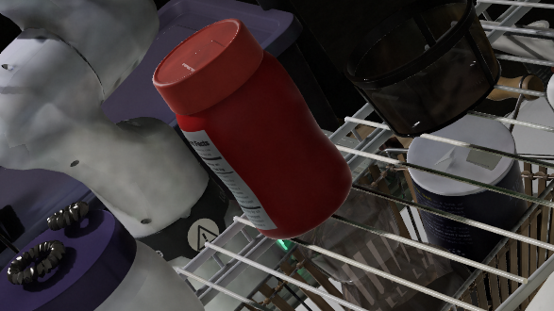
1. For a two-finger grasp, how wide is the small dark container? Use millimetres. Digits only.
83
2. How about the jar at pixel (243, 142), does it exceed 30 millimeters across?
yes
3. What's the as-the-crow-flies distance from the small dark container at pixel (403, 67) to the jar at pixel (243, 142)? Use millimetres. Digits only.
109
4. For this image, determine the depth of the jar at pixel (243, 142). Use millimetres. Digits only.
1024
